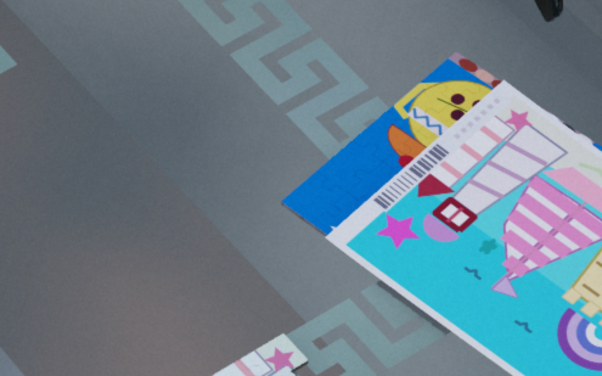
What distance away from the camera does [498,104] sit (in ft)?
5.363

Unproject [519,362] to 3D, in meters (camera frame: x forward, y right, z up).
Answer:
(1.559, 0.080, -0.064)

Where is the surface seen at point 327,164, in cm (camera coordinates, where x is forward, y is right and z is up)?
(161.6, 1.0, 0.9)

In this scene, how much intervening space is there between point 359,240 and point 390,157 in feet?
0.142

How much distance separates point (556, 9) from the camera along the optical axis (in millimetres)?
1605

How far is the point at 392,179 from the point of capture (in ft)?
5.282

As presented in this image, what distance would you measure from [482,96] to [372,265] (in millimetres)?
95

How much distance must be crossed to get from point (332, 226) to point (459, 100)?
8.0cm

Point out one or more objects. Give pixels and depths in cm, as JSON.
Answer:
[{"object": "seaside scene picture card", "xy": [468, 243], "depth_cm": 159.2}, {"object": "blue picture card", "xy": [466, 79], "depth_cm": 164.4}]

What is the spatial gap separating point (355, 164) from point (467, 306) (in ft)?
0.259

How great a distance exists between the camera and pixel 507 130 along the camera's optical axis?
1.627m

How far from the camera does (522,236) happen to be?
5.234 ft

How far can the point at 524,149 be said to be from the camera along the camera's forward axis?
162.2cm

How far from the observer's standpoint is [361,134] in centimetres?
162.6

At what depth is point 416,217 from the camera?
1.600 meters
